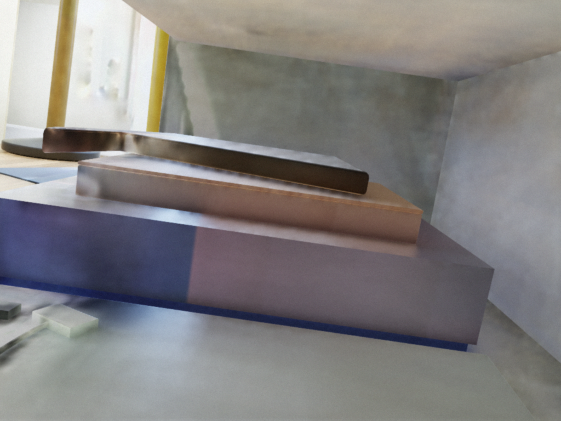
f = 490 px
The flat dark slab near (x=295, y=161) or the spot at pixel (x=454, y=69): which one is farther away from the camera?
the spot at pixel (x=454, y=69)
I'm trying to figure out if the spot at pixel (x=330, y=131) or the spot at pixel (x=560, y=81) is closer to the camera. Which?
the spot at pixel (x=560, y=81)
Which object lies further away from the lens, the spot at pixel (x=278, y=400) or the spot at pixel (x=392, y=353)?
the spot at pixel (x=392, y=353)
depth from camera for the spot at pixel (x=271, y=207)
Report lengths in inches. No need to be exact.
approx. 11 inches
